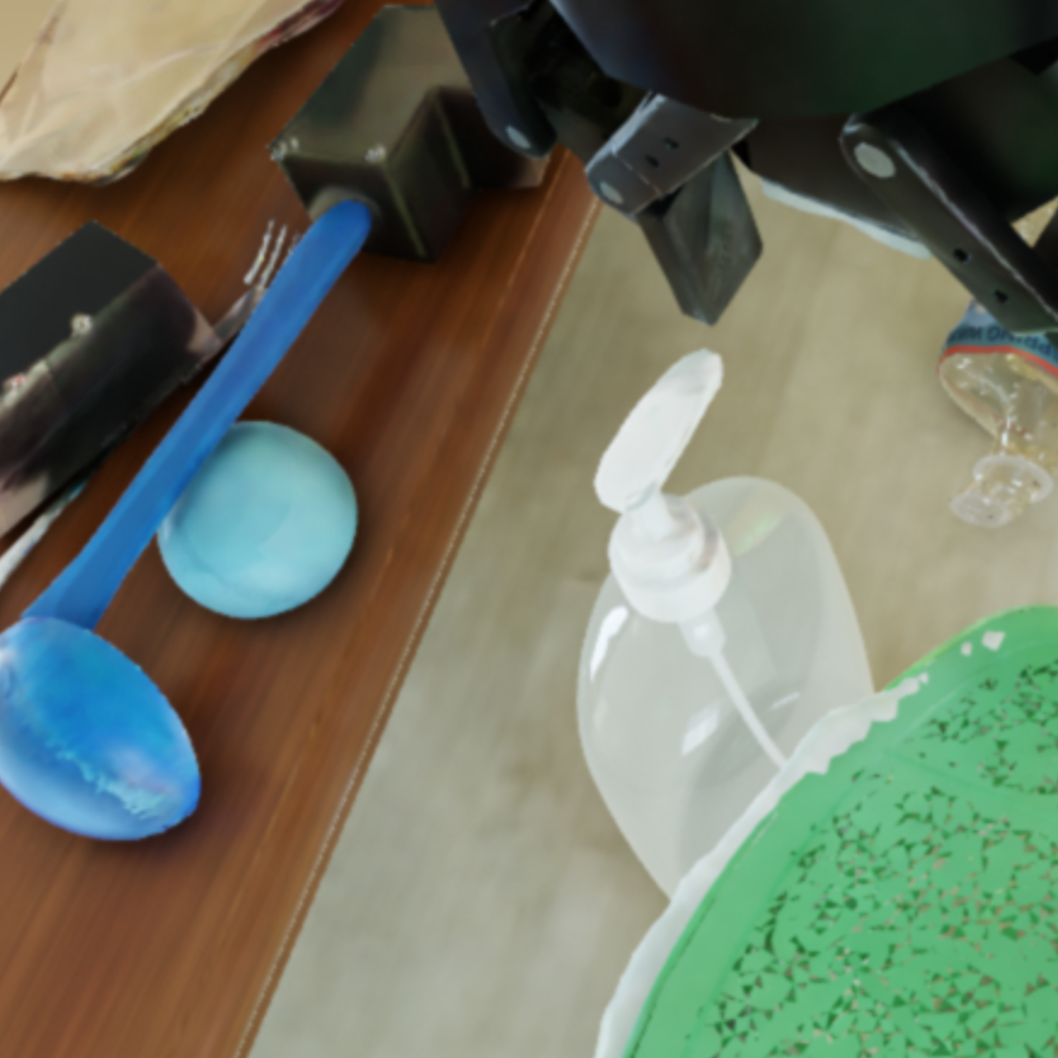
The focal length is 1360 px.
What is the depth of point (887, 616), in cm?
57.2
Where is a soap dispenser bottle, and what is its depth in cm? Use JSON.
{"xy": [696, 727], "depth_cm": 35.7}
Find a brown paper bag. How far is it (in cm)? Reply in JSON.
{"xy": [93, 105], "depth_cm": 54.8}
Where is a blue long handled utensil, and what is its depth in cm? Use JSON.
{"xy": [134, 749], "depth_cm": 37.9}
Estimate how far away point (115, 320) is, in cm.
45.2
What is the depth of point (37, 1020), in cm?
38.2
